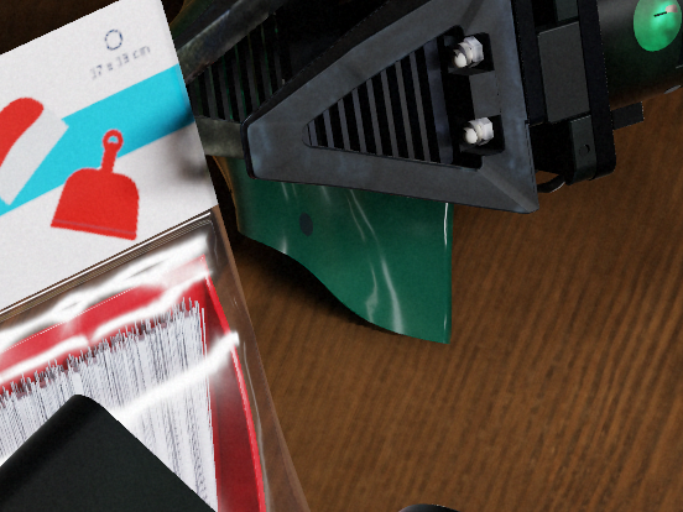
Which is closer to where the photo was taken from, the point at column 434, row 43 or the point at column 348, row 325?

the point at column 434, row 43

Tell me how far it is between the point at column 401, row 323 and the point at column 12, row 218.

0.40 meters

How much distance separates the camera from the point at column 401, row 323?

1.38 meters

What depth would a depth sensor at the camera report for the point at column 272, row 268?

1.39 meters

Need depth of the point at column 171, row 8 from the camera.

1.44 meters

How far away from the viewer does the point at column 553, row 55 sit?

1.01 meters

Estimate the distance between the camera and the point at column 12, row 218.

0.99 meters

